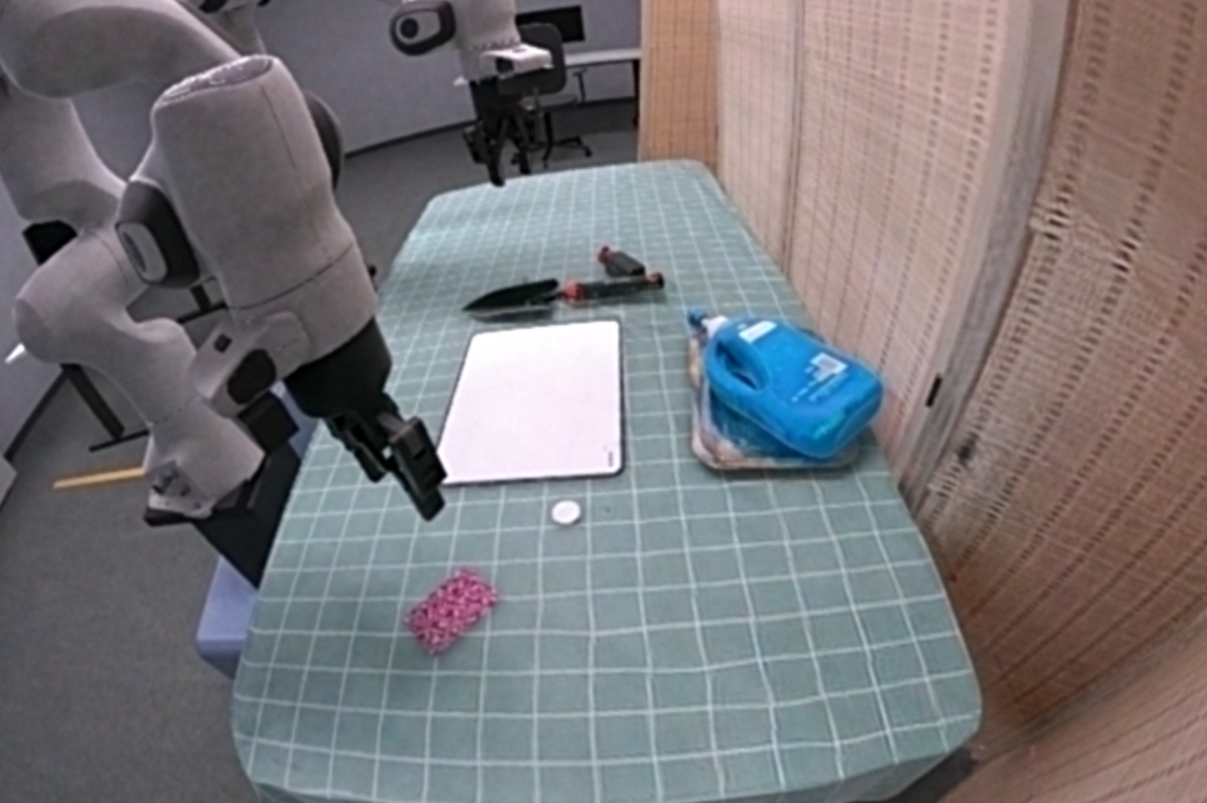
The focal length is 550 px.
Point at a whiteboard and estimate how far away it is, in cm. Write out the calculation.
Position in the image: (518, 391)
Edges: (447, 409), (623, 398)
Size in pixels = sqrt((623 - 447)^2 + (409 - 398)^2) = 176 px
Actual size ≈ 22.8 cm
Distance from the camera = focal length * actual size / size in pixels = 550 * 22.8 / 176 = 71.2 cm
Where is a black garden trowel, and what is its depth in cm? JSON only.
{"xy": [540, 298], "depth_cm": 81.7}
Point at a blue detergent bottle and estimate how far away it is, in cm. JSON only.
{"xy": [838, 396], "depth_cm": 53.2}
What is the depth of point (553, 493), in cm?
58.0
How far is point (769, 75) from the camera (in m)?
0.738
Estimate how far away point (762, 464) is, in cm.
55.7
